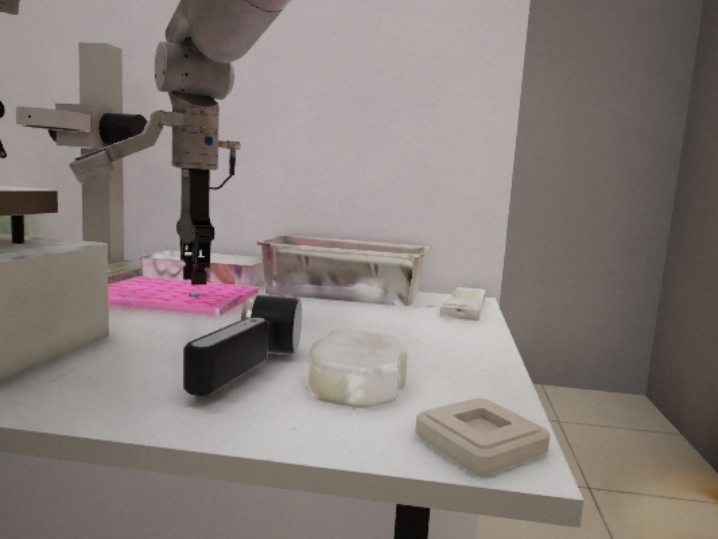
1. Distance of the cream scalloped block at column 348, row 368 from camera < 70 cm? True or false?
true
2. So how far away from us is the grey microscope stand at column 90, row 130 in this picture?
82.4 cm
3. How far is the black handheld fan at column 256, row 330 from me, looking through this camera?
47.1 cm
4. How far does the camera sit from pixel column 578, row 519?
31.4 cm
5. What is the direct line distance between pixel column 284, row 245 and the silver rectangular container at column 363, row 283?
12.7 cm
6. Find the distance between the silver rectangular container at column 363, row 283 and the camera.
79.2 cm
